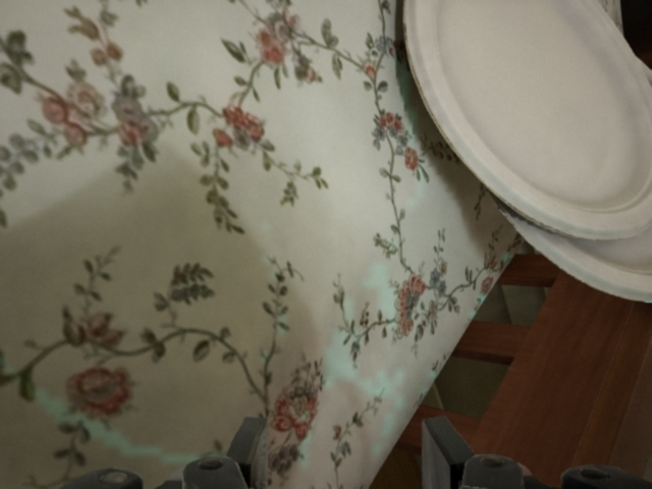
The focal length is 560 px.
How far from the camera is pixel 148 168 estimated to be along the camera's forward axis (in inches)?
9.63

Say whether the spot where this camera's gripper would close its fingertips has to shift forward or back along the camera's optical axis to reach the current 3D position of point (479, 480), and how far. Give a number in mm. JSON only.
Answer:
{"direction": "back", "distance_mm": 55}

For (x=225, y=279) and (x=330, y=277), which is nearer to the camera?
(x=225, y=279)

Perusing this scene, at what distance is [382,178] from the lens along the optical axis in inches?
13.78

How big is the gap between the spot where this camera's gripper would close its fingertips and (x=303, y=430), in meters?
0.148

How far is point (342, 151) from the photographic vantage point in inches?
13.04

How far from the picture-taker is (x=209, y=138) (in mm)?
268

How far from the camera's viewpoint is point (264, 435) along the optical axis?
15.2cm

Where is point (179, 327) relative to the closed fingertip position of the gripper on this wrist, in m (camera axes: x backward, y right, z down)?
(-0.085, -0.070, -0.023)

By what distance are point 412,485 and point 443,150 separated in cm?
155.9

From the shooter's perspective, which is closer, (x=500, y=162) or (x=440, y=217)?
(x=500, y=162)

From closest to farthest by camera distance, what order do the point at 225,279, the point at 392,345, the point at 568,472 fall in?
the point at 568,472, the point at 225,279, the point at 392,345

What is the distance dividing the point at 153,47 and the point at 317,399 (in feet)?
0.643

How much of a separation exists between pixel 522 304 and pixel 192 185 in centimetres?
104.4

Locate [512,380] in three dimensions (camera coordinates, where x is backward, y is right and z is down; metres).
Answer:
(-0.423, 0.140, 0.102)

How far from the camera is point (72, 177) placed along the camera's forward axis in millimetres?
223

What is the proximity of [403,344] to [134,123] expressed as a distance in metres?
0.229

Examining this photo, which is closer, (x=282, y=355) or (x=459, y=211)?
(x=282, y=355)

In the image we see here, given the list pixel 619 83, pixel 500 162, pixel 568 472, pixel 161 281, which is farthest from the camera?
pixel 619 83

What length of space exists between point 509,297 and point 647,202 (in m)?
0.823

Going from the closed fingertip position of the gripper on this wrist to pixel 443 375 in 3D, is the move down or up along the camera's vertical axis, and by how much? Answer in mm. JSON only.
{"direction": "down", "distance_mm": 283}

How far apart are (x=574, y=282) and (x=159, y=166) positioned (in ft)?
1.242

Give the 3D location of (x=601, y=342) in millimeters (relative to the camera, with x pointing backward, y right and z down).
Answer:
(-418, 204, 73)

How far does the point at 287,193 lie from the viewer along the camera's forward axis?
29.8 centimetres

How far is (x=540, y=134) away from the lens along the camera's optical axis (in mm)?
392

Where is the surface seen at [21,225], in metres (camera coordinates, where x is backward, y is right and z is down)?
(-0.209, -0.113, -0.007)

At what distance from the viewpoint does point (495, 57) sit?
398mm
